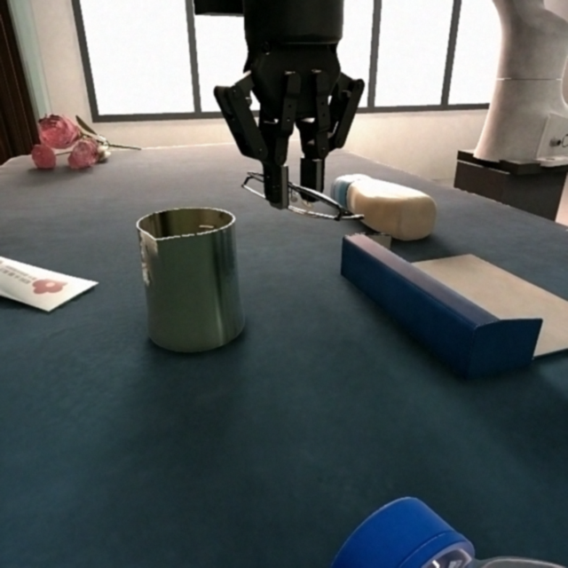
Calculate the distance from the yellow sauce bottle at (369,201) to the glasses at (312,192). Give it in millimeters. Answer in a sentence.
The 3D distance between the yellow sauce bottle at (369,201) and the glasses at (312,192) comes to 154 millimetres.
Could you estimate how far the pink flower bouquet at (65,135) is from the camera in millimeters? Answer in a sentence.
Measured from the camera, the pink flower bouquet at (65,135) is 831 millimetres away.
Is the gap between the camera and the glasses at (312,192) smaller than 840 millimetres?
yes
